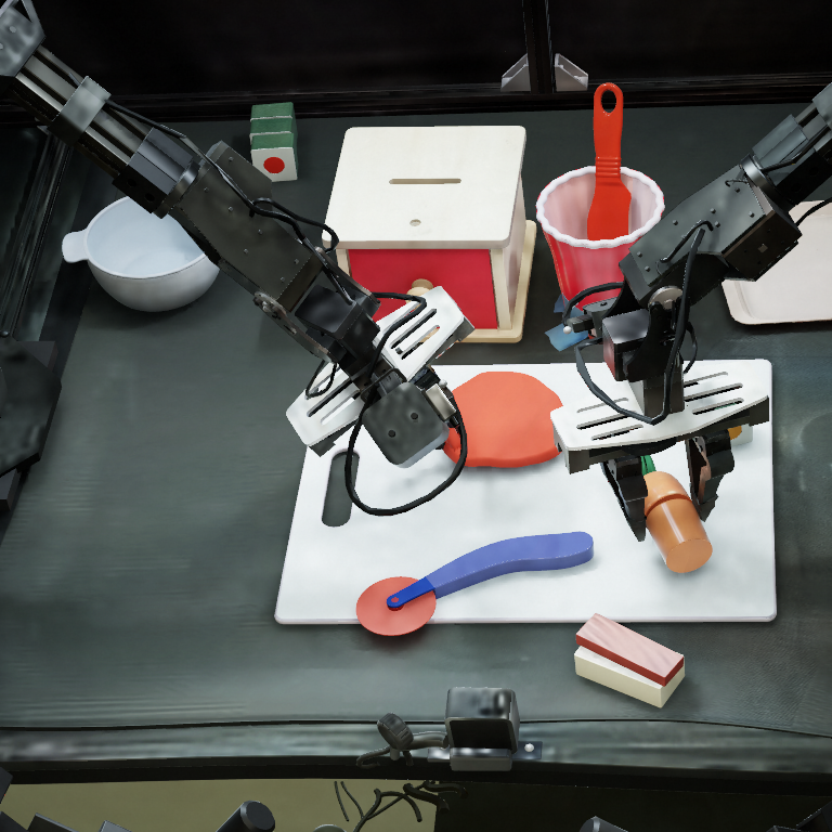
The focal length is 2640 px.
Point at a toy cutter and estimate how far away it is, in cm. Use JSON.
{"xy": [379, 603], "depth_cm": 191.6}
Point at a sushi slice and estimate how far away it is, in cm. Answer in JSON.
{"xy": [272, 157], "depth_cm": 230.4}
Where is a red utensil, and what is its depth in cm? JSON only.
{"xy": [602, 217], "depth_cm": 211.3}
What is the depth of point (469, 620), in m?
1.908
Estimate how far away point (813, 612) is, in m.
1.885
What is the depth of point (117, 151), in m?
1.808
